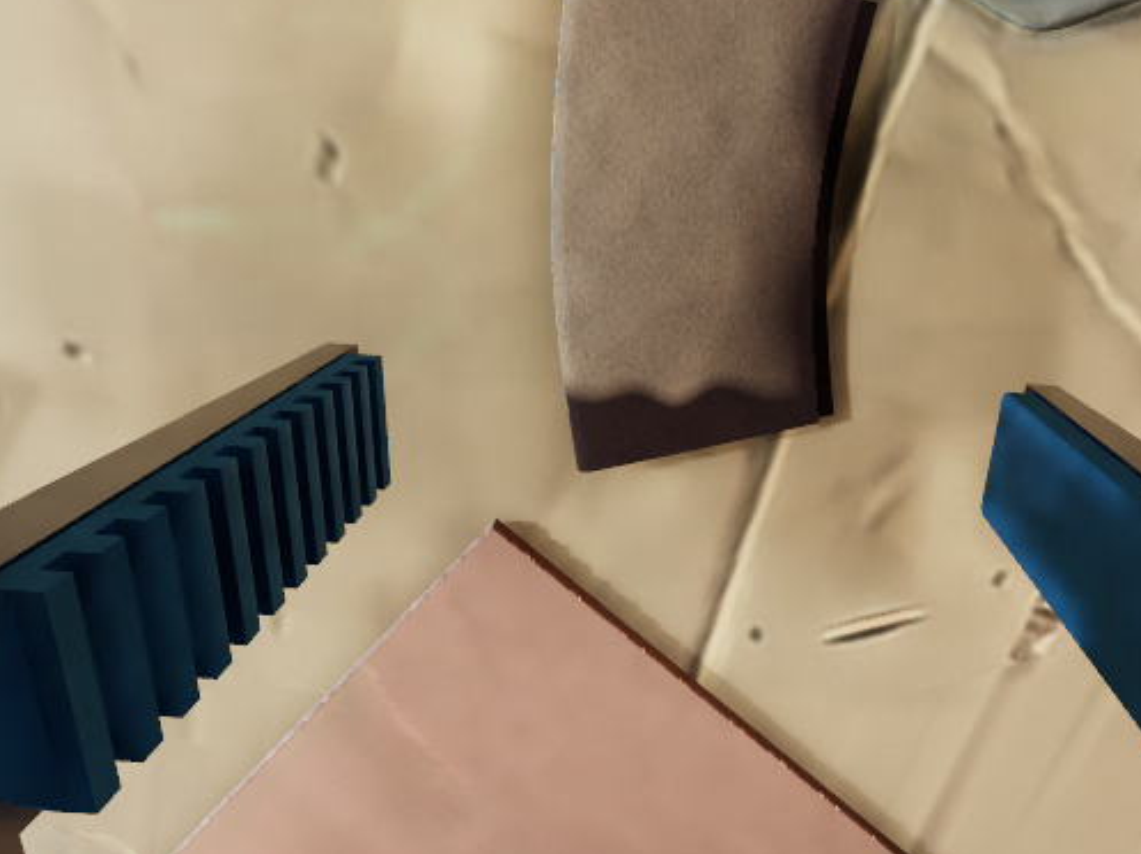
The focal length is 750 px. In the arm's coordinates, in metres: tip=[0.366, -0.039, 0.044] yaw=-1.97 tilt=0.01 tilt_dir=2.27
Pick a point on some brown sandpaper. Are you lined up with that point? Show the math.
Brown sandpaper: at (717, 65)
Spot straight below the gripper: (691, 338)
Gap right in the image: about 0.002 m
Gap up in the image: about 0.043 m
Image right, in the arm's axes = (cos(yaw), sin(yaw)) = (cos(-1.97), sin(-1.97)) = (-0.389, -0.921)
Image up, in the arm's axes = (-sin(yaw), cos(yaw)) = (0.921, -0.389)
Move = gap right * image right + gap up * image up = 0.002 * (-0.389, -0.921) + 0.043 * (0.921, -0.389) = (0.039, -0.019) m
Goal = tip + move = (0.366, -0.039) + (0.039, -0.019) = (0.405, -0.058) m
Length of the move = sqrt(0.039^2 + (-0.019)^2) = 0.043 m
Lined up (within 0.02 m)? 0.043 >= 0.02, so no
